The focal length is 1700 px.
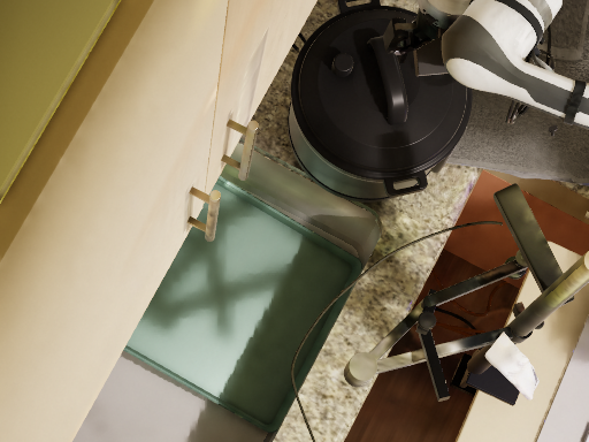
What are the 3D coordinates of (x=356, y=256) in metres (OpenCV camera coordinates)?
(0.107, 0.061, 2.950)

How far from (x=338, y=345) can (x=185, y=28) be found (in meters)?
1.444

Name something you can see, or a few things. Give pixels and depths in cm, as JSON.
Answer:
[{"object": "white cloth", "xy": [503, 347], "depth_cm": 237.6}]

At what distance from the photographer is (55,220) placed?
46.52 inches

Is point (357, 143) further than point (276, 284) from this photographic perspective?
No

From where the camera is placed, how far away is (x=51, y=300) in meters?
1.343

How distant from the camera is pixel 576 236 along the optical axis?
306.9 centimetres

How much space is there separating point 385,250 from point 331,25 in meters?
0.386

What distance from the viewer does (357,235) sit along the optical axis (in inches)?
115.64

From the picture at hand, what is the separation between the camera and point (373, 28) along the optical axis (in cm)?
256.3

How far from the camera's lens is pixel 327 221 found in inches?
115.89

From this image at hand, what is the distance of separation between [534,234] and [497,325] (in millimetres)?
1365

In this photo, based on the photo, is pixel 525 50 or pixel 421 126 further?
pixel 421 126

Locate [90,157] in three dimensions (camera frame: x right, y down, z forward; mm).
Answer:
(-142, -44, 1186)

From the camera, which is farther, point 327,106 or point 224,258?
point 224,258

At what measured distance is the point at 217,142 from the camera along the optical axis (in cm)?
192.4

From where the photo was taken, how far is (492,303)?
361.2 cm

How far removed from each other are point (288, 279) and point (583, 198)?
0.520 metres
